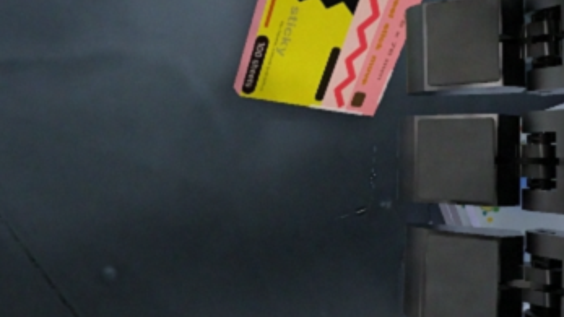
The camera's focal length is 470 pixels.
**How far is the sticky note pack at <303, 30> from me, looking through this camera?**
Somewhere near 21.1 centimetres.

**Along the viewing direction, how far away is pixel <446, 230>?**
14.7 centimetres from the camera.

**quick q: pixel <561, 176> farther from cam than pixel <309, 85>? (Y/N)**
N

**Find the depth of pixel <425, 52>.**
Close to 15.0 centimetres.

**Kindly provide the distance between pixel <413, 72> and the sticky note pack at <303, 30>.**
About 7.3 centimetres, straight-line.

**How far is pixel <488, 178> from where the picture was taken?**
14.3 centimetres, roughly.

